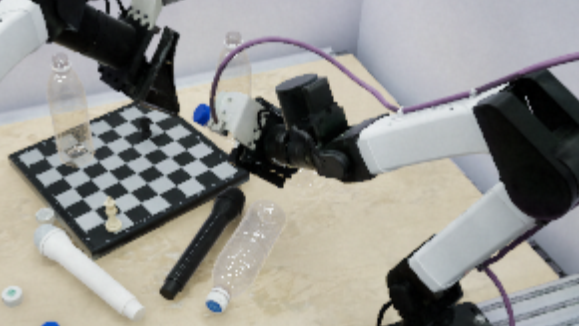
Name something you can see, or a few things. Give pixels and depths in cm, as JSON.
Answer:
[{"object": "black microphone", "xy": [224, 205], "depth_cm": 112.6}, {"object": "white microphone", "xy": [50, 235], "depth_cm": 105.2}]

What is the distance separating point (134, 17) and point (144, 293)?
0.41 metres

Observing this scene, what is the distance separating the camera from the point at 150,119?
1.29 metres

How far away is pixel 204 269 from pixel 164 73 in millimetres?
333

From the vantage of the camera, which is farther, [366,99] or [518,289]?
[366,99]

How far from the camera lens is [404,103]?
1.51 m

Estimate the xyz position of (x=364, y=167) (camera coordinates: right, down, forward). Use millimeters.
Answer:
(86, 5, 839)

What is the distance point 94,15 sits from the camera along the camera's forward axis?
81.4 centimetres

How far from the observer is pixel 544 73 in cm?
71.2

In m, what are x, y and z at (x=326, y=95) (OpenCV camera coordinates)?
(0.045, -0.084, 0.900)

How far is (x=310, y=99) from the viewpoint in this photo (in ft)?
2.89

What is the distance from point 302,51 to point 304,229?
568 mm

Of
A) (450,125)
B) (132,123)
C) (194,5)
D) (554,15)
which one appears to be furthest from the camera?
(194,5)

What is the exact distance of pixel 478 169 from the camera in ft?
4.30

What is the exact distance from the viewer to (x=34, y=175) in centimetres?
120.1

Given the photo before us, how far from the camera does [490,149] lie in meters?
0.69

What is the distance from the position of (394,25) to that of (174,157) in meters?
0.54

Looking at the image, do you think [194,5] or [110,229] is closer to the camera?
[110,229]
